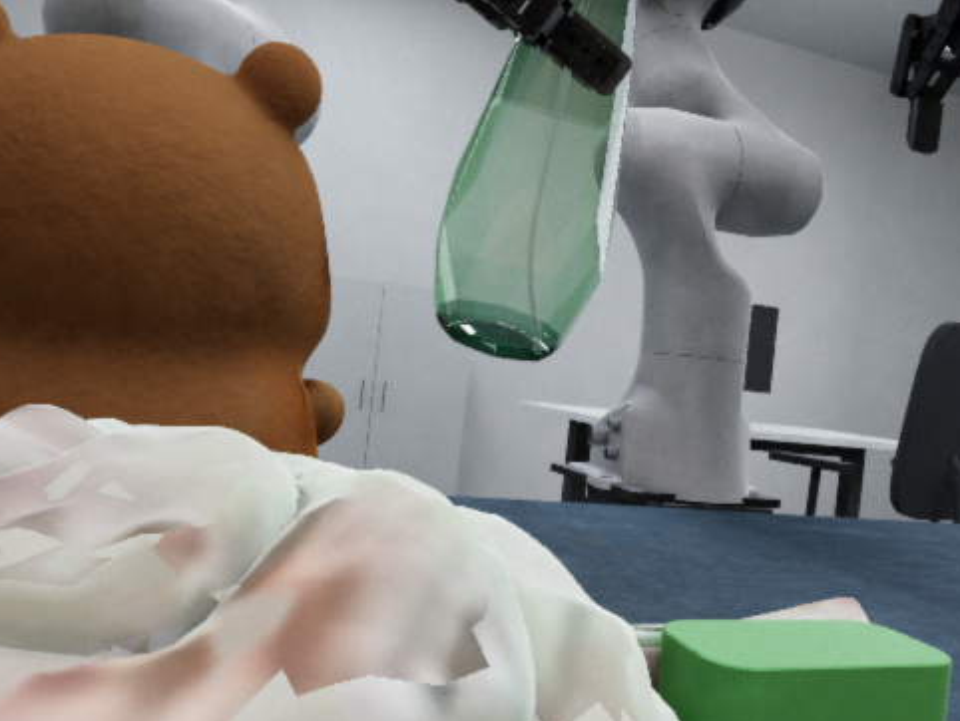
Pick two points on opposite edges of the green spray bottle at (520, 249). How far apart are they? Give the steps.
True size ≈ 15.1 cm
Edge pixels: (492, 356), (570, 69)
Size in pixels = √((570 − 492)² + (356 − 69)²) = 297 px
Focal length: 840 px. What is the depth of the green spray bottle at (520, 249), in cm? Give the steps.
Distance = focal length × true size / size in pixels = 840 × 15.1 / 297 = 42.7 cm
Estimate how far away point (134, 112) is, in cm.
19.1
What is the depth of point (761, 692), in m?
0.155
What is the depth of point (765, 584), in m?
0.492
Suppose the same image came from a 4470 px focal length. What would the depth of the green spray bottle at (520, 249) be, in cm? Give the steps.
Distance = focal length × true size / size in pixels = 4470 × 15.1 / 297 = 227.3 cm
